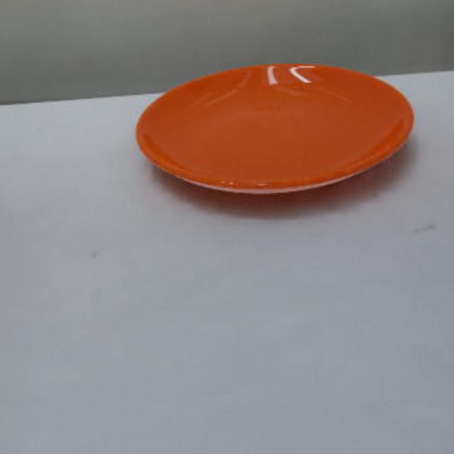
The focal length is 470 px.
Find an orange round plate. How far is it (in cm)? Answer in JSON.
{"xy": [198, 133], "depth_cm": 29.2}
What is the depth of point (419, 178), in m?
0.236
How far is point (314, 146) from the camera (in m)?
0.261
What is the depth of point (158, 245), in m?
0.223
